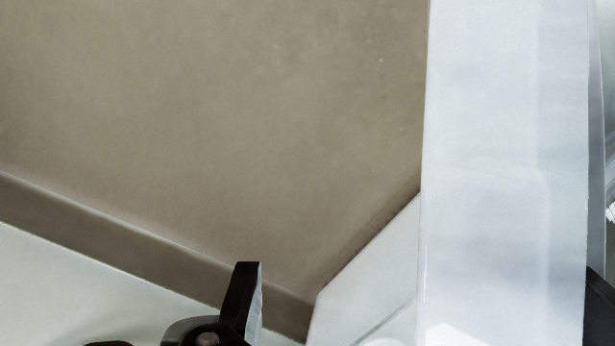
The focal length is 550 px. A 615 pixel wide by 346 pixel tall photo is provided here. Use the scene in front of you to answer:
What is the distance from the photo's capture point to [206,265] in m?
1.54

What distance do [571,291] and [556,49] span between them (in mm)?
60

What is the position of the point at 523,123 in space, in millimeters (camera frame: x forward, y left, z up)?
(136, -54, 12)

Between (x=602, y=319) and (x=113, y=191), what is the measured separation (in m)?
1.41

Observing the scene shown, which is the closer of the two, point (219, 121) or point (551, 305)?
point (551, 305)

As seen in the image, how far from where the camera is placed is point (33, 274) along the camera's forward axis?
135.9 centimetres

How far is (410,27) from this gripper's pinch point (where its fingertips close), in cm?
79.1

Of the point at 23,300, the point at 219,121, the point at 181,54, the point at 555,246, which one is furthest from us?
the point at 23,300

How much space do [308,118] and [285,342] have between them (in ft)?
2.32

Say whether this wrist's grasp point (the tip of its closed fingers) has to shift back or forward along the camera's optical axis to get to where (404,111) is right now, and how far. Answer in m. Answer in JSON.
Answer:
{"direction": "forward", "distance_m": 0.857}

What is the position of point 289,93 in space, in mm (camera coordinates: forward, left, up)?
(1058, 34, 153)

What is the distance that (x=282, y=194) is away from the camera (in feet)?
4.20

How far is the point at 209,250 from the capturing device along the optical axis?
1.52 metres

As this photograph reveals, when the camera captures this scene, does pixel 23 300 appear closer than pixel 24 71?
No

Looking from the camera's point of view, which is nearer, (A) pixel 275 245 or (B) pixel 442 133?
(B) pixel 442 133

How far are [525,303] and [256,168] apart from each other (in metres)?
1.11

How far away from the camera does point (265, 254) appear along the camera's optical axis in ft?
4.84

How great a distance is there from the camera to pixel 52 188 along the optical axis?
4.849 ft

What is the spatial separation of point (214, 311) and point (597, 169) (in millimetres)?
1408

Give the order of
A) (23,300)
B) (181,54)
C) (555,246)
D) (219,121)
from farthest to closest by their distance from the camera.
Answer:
(23,300) → (219,121) → (181,54) → (555,246)

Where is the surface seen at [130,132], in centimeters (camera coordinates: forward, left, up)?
(124.2, 40.3, 9.3)

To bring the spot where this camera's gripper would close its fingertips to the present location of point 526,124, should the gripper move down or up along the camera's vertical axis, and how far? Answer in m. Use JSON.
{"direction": "up", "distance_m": 0.043}

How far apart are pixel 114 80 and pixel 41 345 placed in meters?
0.65

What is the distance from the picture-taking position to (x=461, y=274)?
14.0cm

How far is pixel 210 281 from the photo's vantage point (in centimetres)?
152.3

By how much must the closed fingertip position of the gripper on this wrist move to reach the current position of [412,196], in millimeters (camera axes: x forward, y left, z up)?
(1018, -199, -20)

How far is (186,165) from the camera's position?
1283 millimetres
